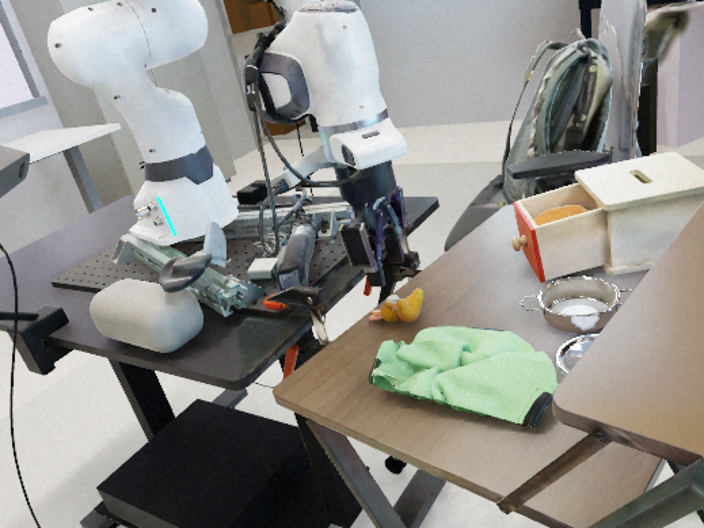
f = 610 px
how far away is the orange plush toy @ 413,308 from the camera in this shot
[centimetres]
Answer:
84.9 cm
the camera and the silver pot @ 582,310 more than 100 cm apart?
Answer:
No
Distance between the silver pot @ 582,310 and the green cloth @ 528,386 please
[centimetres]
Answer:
20.6 cm
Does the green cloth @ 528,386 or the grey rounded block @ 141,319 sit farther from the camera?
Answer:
The grey rounded block
